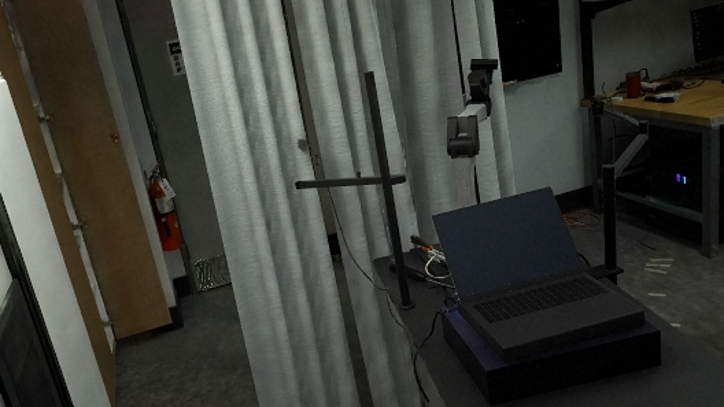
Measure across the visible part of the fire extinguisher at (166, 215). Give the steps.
Physical size ~ 51.2 cm
Edge pixels: (155, 166), (175, 249)
Size in pixels = sqrt((175 - 155)**2 + (249 - 166)**2) = 85 px
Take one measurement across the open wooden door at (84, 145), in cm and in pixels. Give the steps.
Physical size ~ 31.9 cm
Edge pixels: (57, 153), (119, 135)
Size in pixels = sqrt((119 - 57)**2 + (153 - 135)**2) = 65 px
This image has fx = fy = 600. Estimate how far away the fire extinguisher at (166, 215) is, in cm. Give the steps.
Depth = focal length * physical size / size in pixels = 600 * 51.2 / 85 = 361.4 cm
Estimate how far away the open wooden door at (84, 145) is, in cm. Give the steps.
Depth = focal length * physical size / size in pixels = 600 * 31.9 / 65 = 294.5 cm
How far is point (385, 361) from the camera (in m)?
2.31
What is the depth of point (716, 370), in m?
1.30
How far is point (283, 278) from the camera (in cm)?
227.3
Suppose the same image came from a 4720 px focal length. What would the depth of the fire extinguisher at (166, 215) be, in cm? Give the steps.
Depth = focal length * physical size / size in pixels = 4720 * 51.2 / 85 = 2843.1 cm
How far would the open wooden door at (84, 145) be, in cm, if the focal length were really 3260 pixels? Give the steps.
Depth = focal length * physical size / size in pixels = 3260 * 31.9 / 65 = 1599.9 cm
